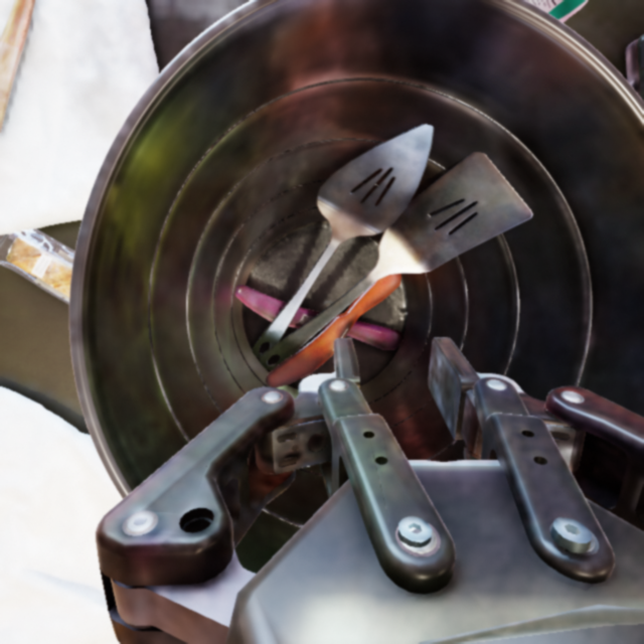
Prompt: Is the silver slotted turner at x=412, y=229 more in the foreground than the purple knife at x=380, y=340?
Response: yep

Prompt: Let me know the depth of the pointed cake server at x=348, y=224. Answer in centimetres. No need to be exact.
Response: 34 cm

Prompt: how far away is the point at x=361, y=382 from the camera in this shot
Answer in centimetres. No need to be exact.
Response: 46 cm

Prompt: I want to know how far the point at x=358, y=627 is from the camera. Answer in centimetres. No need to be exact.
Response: 6 cm

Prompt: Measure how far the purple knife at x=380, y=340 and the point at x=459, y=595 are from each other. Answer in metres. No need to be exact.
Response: 0.38 m

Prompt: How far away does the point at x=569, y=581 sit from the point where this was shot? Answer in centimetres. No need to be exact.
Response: 7 cm

